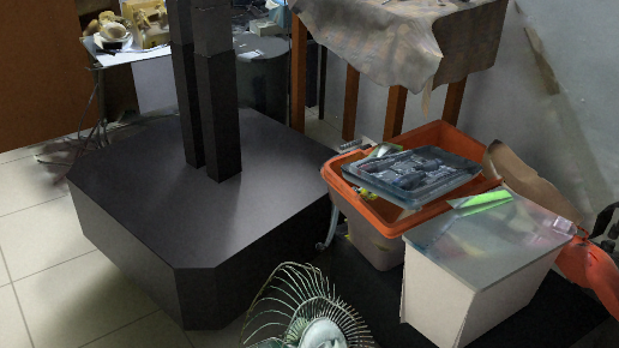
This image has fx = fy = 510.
### How distant is the bright green strip located at (469,201) from the spot at (366,313)?
41.1 centimeters

### From this vantage point, how far off is the bright green strip located at (469,201)?
100.9 centimeters

### Estimate the distance from the camera to the white plastic box located at (469,283).
82.9 centimeters

### Would you say the spot at (438,193) lies more than 50 centimeters from where the camera is?
yes

### Judging from the image, how far is the dark grey tool case located at (406,178) from the white plastic box located at (469,283)?
22.5 centimeters

